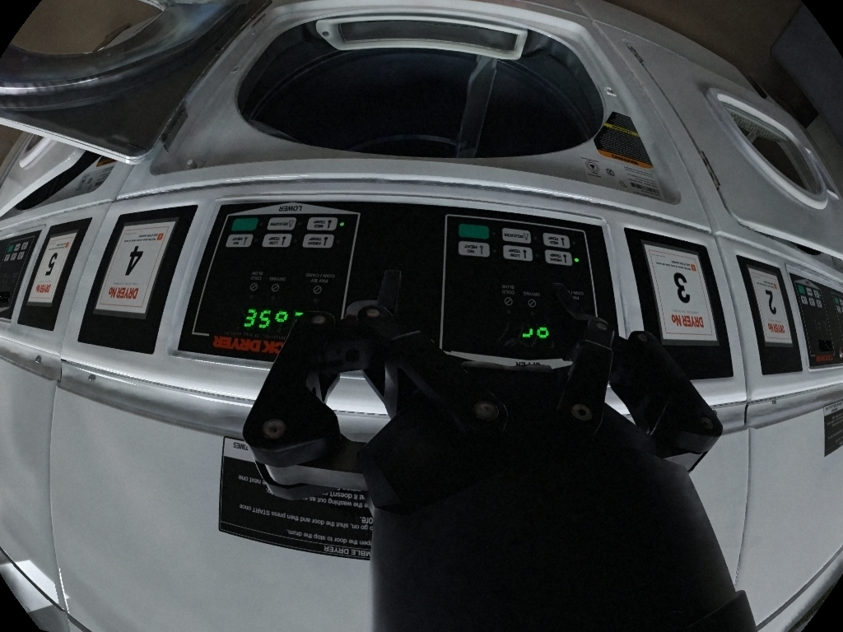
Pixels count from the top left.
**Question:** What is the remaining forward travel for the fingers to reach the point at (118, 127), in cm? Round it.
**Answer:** 16

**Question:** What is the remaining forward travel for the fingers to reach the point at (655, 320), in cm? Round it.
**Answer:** 4

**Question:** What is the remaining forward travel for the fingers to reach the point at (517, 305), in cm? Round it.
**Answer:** 5

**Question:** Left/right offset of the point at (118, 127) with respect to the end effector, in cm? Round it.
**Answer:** left 36

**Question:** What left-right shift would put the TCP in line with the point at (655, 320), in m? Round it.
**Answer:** right 0.17

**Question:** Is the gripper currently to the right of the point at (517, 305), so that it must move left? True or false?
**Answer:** False.

